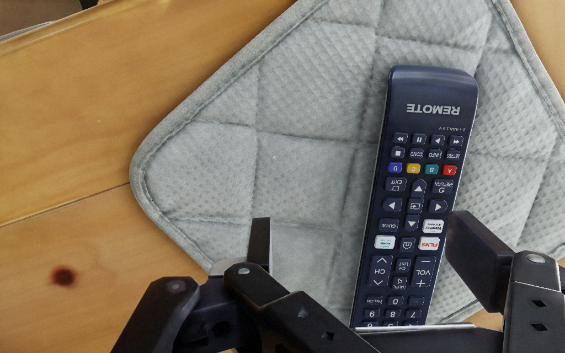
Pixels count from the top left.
farther one between pixel <289, 305> and pixel <273, 44> ... pixel <273, 44>
pixel <216, 321>/the remote control located at <405, 185> farther from lens ... the remote control located at <405, 185>
pixel <415, 130> vs pixel <205, 352> farther ... pixel <415, 130>
